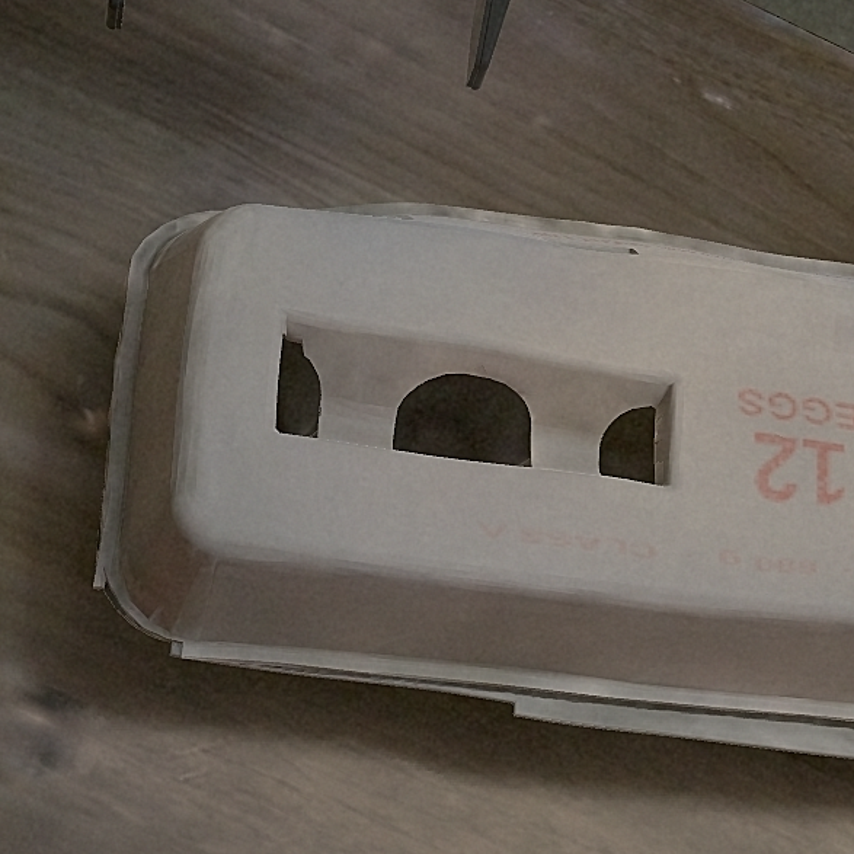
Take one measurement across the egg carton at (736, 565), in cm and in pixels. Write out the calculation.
Actual size ≈ 11.3 cm
Edges: (715, 741), (774, 254)
Size in the image = √((774 − 715)² + (741 − 254)²) = 491 px
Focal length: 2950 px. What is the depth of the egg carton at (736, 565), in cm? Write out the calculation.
Depth = focal length × actual size / size in the image = 2950 × 11.3 / 491 = 67.9 cm
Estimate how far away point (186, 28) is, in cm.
75.9
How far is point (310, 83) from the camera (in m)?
0.76
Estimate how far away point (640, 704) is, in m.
0.66
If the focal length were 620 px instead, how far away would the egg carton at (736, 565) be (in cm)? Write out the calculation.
Depth = focal length × actual size / size in the image = 620 × 11.3 / 491 = 14.3 cm
